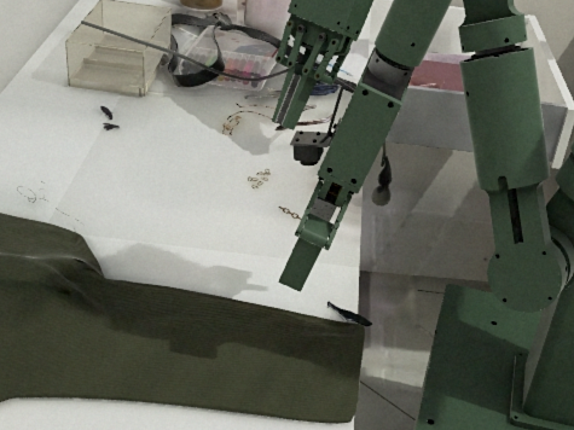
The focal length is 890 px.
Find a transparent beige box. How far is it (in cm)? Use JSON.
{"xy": [92, 51], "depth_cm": 127.5}
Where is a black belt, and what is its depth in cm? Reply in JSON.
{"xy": [224, 23], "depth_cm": 147.4}
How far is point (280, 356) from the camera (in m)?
0.870
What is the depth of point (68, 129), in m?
1.205
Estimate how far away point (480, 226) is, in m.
2.238
